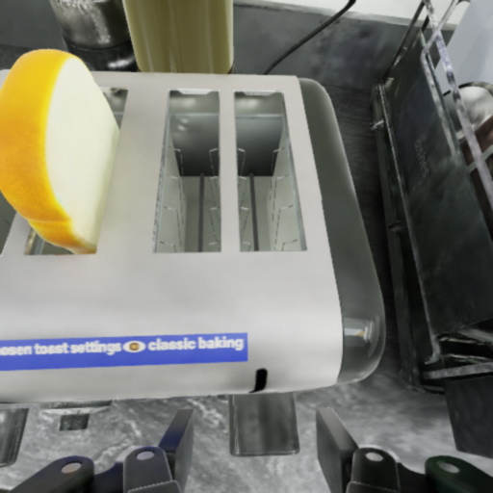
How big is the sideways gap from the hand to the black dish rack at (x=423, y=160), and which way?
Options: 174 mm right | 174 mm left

174 mm right

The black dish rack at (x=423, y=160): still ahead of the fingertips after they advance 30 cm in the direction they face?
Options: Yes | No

No

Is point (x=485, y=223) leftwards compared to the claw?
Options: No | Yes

No

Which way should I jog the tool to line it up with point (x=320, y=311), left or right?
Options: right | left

right

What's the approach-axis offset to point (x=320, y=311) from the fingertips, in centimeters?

1.1 cm

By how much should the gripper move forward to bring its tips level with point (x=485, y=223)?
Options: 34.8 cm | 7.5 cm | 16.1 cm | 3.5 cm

7.5 cm

